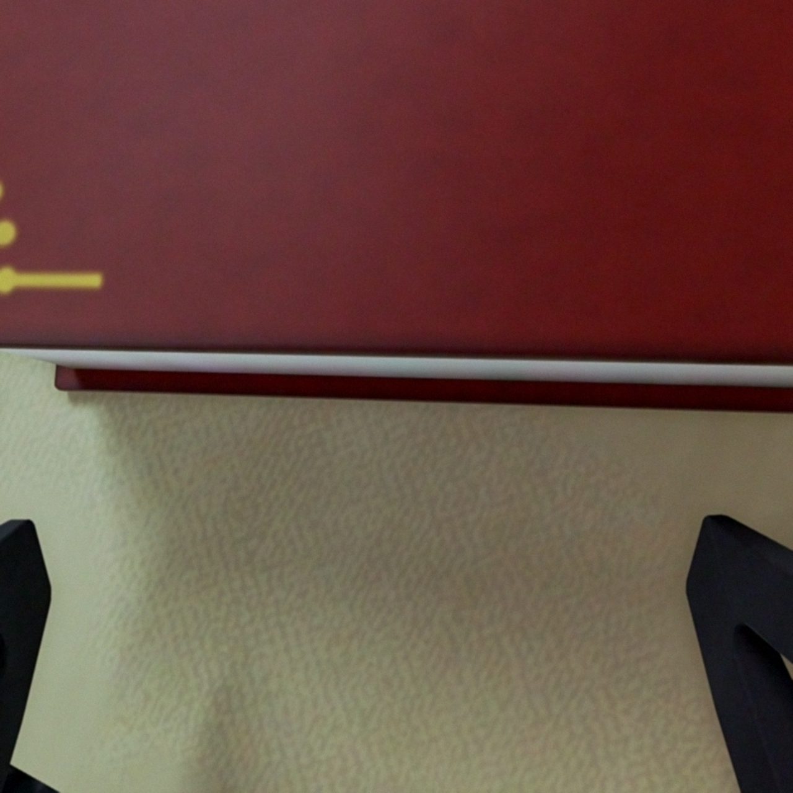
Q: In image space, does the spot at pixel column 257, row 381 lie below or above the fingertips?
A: Above.
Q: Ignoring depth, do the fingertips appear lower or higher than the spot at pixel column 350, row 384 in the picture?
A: Lower.
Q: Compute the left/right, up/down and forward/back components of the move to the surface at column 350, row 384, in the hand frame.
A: 3 mm to the left / 6 mm up / 35 mm forward.
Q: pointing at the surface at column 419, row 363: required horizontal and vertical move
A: 7 mm to the right / 19 mm up.
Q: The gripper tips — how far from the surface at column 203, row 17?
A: Roughly 70 mm.
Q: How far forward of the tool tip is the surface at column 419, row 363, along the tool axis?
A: Roughly 19 mm.
